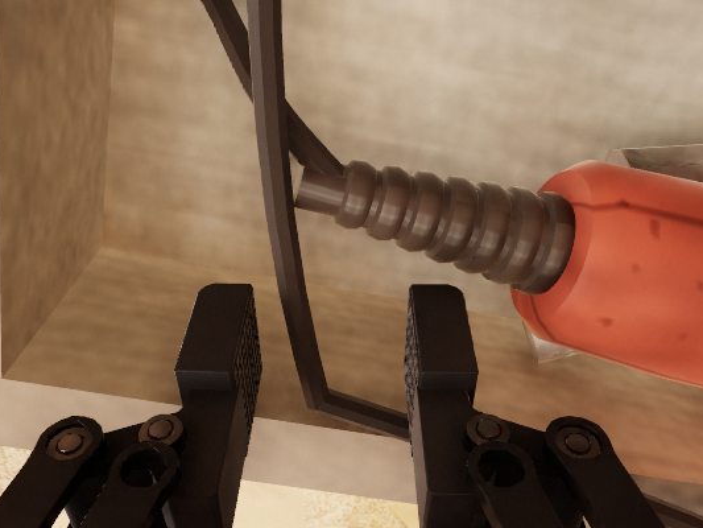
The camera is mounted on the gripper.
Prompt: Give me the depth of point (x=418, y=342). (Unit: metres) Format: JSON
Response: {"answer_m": 0.090}

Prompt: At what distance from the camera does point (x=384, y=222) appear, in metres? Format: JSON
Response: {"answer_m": 0.094}

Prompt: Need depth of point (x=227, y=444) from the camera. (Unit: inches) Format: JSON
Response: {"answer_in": 3.2}

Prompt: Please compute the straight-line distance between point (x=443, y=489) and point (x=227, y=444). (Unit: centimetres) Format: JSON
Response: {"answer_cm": 2.6}

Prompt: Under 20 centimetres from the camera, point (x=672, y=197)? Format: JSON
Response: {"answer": true}

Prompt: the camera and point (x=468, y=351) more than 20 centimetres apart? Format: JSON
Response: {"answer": false}

